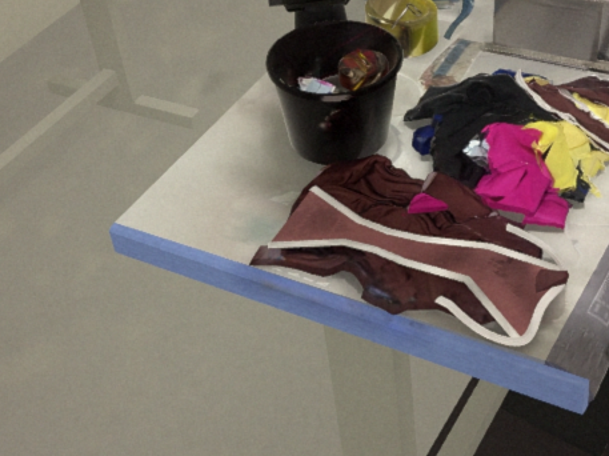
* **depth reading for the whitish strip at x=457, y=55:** 137.0 cm.
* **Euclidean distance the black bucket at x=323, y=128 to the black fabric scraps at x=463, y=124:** 15.6 cm.
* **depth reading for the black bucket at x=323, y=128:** 117.8 cm.
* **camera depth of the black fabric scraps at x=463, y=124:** 117.3 cm.
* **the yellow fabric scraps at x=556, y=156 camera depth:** 113.3 cm.
